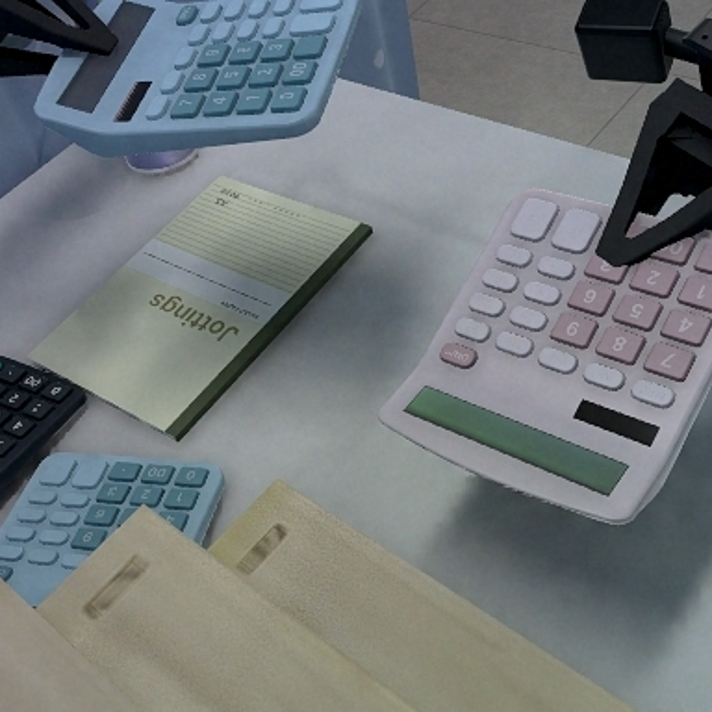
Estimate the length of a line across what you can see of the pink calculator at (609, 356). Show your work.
True size ≈ 12.3 cm
Opposite edges: (462, 285), (703, 402)
Size in the image = sqrt((703 - 462)^2 + (402 - 285)^2) = 268 px
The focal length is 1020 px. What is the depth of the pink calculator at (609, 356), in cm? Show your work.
Distance = focal length * true size / size in the image = 1020 * 12.3 / 268 = 46.8 cm
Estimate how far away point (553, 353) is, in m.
0.453
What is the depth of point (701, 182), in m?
0.478
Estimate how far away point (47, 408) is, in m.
0.653
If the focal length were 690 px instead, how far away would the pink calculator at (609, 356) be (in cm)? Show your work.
Distance = focal length * true size / size in the image = 690 * 12.3 / 268 = 31.7 cm
